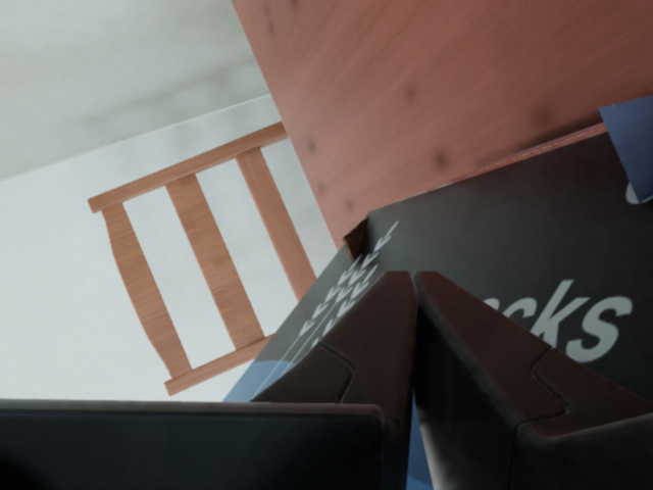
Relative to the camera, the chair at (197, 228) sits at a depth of 127.6cm.
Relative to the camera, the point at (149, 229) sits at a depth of 178.6cm.
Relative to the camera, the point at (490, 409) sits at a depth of 6.3cm.
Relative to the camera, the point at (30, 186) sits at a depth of 172.1cm.
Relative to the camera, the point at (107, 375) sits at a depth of 168.7cm.
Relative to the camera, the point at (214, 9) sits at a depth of 124.6cm.
